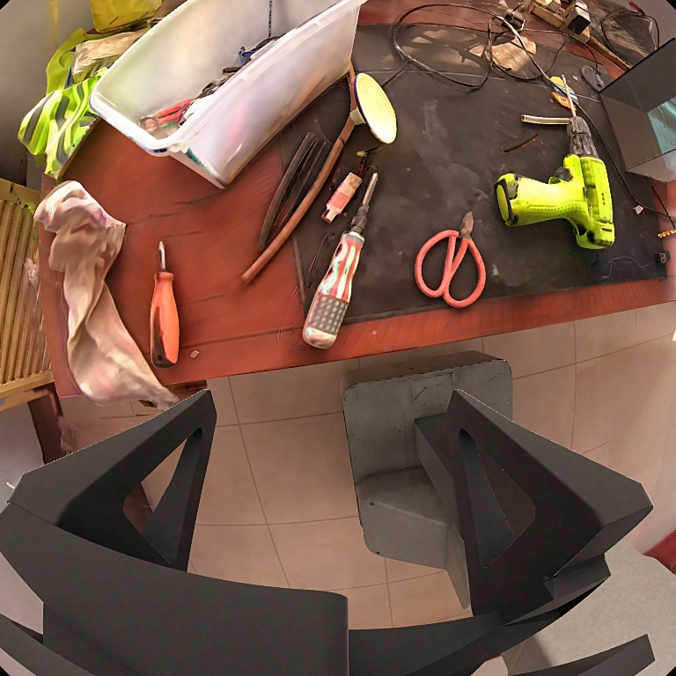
<question>Which one is deeper in the image, the green cordless drill at (566, 191) or the spot at pixel (126, 63)? Return JSON.</question>
<answer>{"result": "green cordless drill at (566, 191)"}</answer>
<question>How far away from the viewer does the red scissors at (450, 268) sit (m)? Return JSON.</question>
<answer>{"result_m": 0.327}</answer>
<question>The striped screwdriver at (334, 289) to the red scissors at (450, 268), how far (m)? Return JSON.</question>
<answer>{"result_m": 0.129}</answer>
<question>the orange handled screwdriver at (169, 341) further than 0.8 meters from cam
Return JSON.</question>
<answer>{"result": false}</answer>
<question>I want to know how far the striped screwdriver at (334, 289) is from the camera. [m] Return JSON.</question>
<answer>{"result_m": 0.303}</answer>
<question>The spot at pixel (69, 109) — depth (m)? Return JSON.</question>
<answer>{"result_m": 0.262}</answer>
